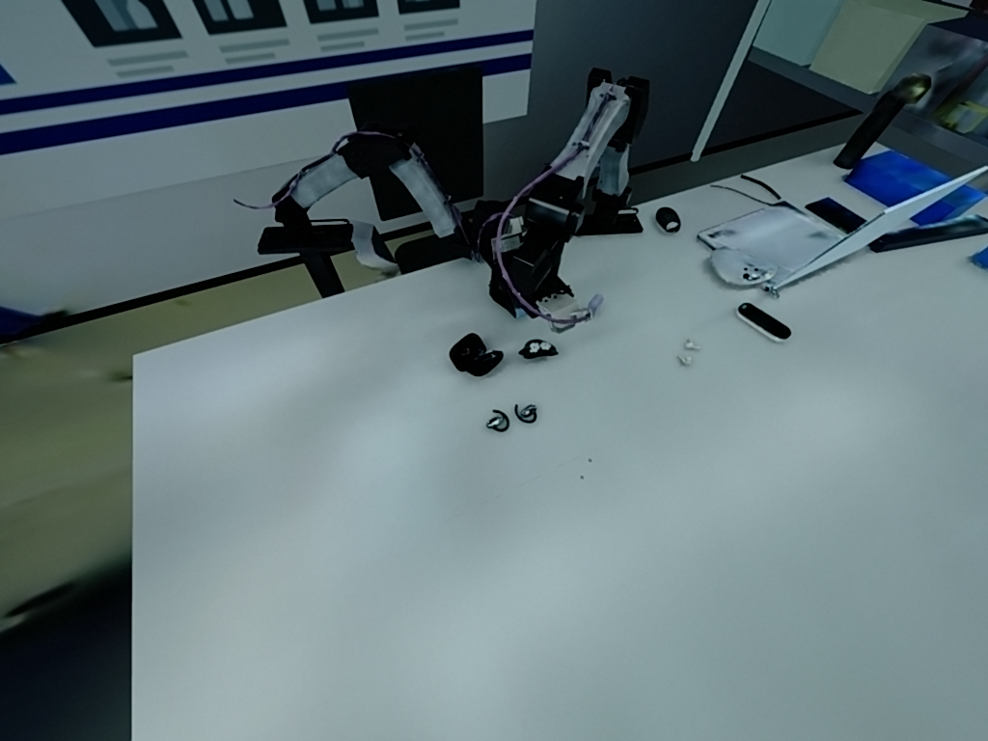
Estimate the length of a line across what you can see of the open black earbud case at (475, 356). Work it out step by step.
True size ≈ 9.1 cm
Edge pixels: (459, 340), (490, 371)
Apparent size = √((490 − 459)² + (371 − 340)²) = 44 px
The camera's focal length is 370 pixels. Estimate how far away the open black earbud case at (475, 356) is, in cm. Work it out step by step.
Depth = focal length × true size / apparent size = 370 × 9.1 / 44 = 76.5 cm
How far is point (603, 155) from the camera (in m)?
0.741
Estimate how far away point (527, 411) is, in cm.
68.9
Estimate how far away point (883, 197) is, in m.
1.110
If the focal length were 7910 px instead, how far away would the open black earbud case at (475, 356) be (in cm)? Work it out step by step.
Depth = focal length × true size / apparent size = 7910 × 9.1 / 44 = 1635.9 cm
